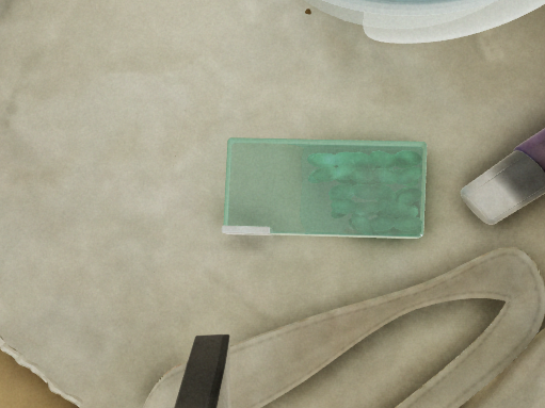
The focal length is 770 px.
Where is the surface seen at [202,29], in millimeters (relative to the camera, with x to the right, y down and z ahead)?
(-28, -71, 313)

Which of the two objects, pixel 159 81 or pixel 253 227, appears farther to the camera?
pixel 159 81

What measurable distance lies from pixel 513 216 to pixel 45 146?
187 mm

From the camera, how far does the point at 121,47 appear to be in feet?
1.028

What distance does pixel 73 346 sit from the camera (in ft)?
0.963

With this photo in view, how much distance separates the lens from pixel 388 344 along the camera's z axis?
29.2 centimetres

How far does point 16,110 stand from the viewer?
311mm

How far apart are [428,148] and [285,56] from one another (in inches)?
2.66

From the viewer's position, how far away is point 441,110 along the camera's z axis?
0.994ft

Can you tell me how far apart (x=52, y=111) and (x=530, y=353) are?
8.04 inches

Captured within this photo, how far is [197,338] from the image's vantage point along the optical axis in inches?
5.96

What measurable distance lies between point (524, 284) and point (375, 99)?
0.301 feet

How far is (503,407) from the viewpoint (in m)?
0.260

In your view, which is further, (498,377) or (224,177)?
(224,177)

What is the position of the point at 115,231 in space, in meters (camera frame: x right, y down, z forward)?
(-0.062, 0.011, 0.305)

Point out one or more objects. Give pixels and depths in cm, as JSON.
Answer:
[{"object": "glue stick", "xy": [529, 182], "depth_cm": 27.8}]

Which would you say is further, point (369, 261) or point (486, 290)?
point (369, 261)

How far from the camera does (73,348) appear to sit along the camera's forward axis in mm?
293
